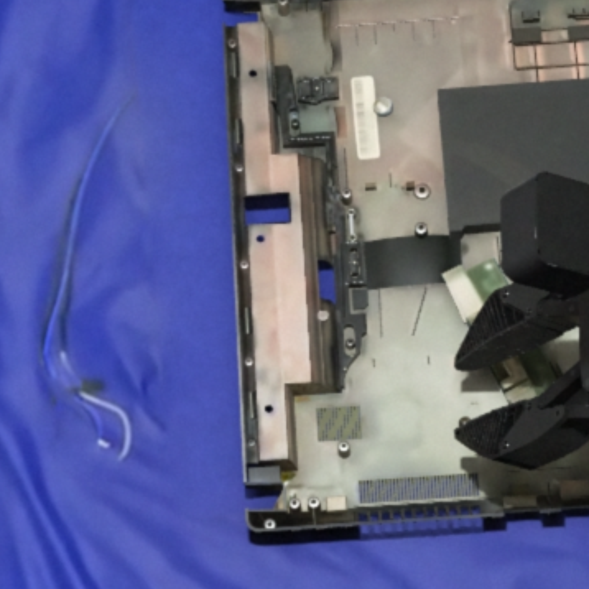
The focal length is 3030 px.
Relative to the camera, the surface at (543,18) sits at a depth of six feet.
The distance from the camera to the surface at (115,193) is six feet.
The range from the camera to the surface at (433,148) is six feet.
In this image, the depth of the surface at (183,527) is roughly five feet.
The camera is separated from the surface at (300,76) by six feet.
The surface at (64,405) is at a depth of five feet.
